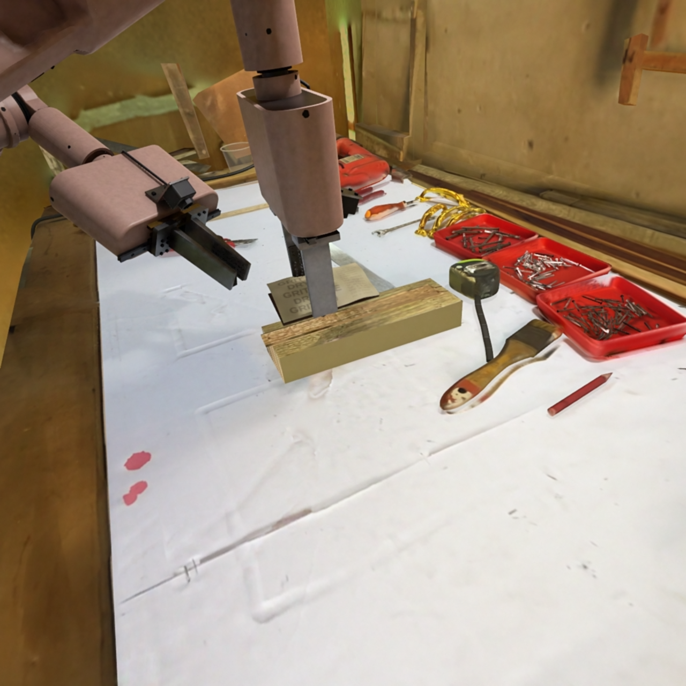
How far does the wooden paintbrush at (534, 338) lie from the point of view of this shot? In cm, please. Around 49.2 cm
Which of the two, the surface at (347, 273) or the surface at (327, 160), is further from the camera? The surface at (347, 273)
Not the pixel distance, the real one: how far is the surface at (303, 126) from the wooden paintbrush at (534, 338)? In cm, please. Around 32.3 cm
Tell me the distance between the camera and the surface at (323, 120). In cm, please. Around 32.8 cm
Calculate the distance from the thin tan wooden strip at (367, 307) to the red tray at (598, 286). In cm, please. Around 29.1 cm
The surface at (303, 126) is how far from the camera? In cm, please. Around 32.3 cm
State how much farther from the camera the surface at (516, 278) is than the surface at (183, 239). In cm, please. Around 8.6 cm
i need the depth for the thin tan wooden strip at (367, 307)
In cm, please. Around 52.4 cm
